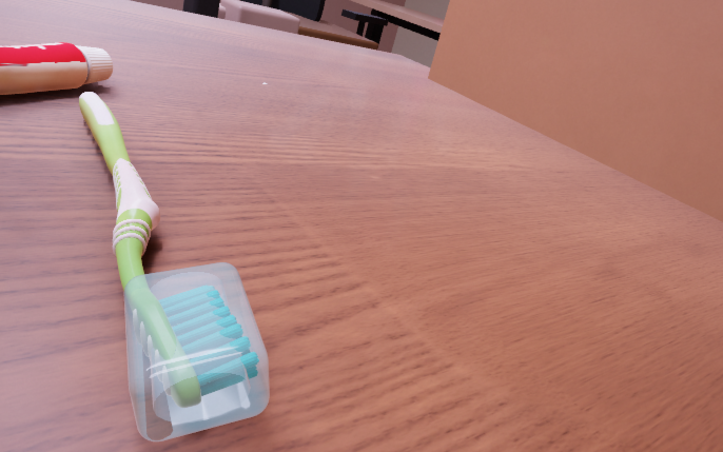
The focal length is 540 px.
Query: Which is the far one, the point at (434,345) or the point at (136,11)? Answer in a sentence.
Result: Comparing the point at (434,345) with the point at (136,11), the object at greater depth is the point at (136,11).
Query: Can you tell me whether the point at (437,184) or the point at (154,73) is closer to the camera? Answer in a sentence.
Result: Depth-wise, of the point at (437,184) and the point at (154,73), the nearer is the point at (437,184).
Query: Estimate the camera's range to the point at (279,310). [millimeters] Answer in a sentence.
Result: The range from the camera to the point at (279,310) is 149 millimeters.
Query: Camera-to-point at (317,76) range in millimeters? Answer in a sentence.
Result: The picture puts the point at (317,76) at a depth of 478 millimeters.
